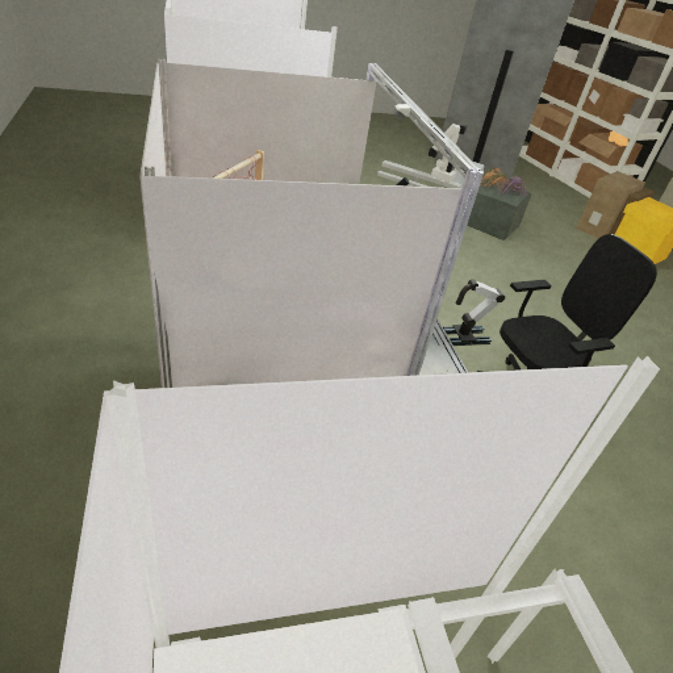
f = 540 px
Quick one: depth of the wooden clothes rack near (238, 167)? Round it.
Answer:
Approximately 2.6 m
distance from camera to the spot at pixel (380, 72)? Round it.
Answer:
Approximately 2.6 m
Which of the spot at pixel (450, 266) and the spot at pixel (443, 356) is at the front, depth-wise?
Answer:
The spot at pixel (450, 266)
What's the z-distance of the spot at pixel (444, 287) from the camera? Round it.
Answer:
Approximately 2.0 m
